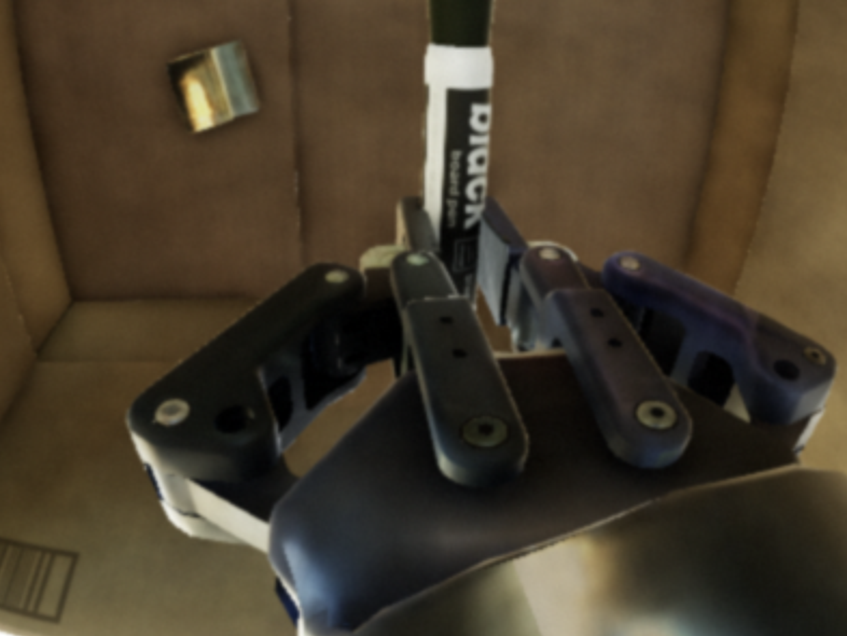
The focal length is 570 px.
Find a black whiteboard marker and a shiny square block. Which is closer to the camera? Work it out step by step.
Black whiteboard marker: at (449, 104), depth: about 13.5 cm
Shiny square block: at (223, 70), depth: about 31.3 cm
Depths: 13.5 < 31.3
Closer: black whiteboard marker
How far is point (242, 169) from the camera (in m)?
0.344
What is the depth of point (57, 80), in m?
0.318
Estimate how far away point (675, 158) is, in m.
0.335
